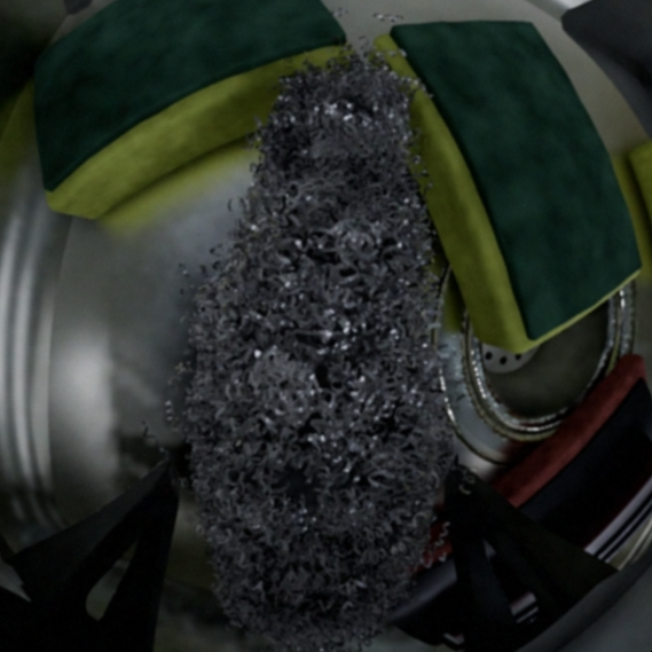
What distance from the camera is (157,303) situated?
0.093 meters

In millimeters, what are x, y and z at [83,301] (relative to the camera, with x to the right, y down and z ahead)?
(-84, -8, 91)

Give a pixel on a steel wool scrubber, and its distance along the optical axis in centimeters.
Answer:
(328, 505), 5.2 centimeters

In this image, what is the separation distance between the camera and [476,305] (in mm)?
87

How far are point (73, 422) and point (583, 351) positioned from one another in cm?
22.6

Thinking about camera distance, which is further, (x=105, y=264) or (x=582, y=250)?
(x=105, y=264)

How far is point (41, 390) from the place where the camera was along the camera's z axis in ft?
0.304

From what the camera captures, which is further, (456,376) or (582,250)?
(456,376)

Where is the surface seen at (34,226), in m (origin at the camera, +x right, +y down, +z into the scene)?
(-0.106, -0.035, 0.080)

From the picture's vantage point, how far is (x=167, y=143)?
70 millimetres

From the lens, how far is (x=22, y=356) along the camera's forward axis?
87 millimetres

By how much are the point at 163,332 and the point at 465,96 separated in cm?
11.0

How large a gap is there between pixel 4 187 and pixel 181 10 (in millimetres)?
83

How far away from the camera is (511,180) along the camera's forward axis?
65 millimetres

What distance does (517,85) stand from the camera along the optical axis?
0.199ft

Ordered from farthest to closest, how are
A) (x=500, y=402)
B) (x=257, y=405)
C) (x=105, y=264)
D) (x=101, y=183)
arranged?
(x=500, y=402)
(x=105, y=264)
(x=101, y=183)
(x=257, y=405)

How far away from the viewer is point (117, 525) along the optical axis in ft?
0.181

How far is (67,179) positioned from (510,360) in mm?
195
